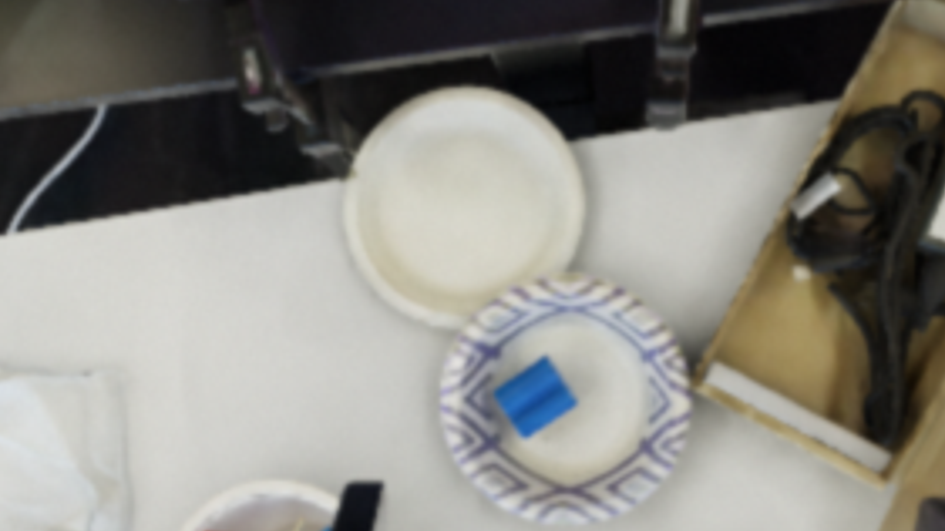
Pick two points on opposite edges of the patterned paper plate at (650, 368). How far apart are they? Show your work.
Physical size ≈ 15.1 cm
Edge pixels: (477, 312), (655, 490)
Apparent size = √((655 − 477)² + (490 − 312)²) = 252 px
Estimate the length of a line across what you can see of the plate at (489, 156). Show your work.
Physical size ≈ 15.0 cm
Edge pixels: (357, 259), (565, 141)
Apparent size = √((565 − 357)² + (259 − 141)²) = 239 px
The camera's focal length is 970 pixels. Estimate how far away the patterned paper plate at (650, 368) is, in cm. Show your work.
Distance from the camera = focal length × physical size / apparent size = 970 × 15.1 / 252 = 58.1 cm
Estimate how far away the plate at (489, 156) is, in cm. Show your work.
Distance from the camera = focal length × physical size / apparent size = 970 × 15.0 / 239 = 60.9 cm
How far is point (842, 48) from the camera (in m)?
1.292
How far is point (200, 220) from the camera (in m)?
0.648
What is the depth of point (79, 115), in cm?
144.3
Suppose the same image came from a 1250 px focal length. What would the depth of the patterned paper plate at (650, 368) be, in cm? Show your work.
Distance from the camera = focal length × physical size / apparent size = 1250 × 15.1 / 252 = 74.9 cm
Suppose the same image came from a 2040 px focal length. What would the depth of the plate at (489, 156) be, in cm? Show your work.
Distance from the camera = focal length × physical size / apparent size = 2040 × 15.0 / 239 = 128.0 cm
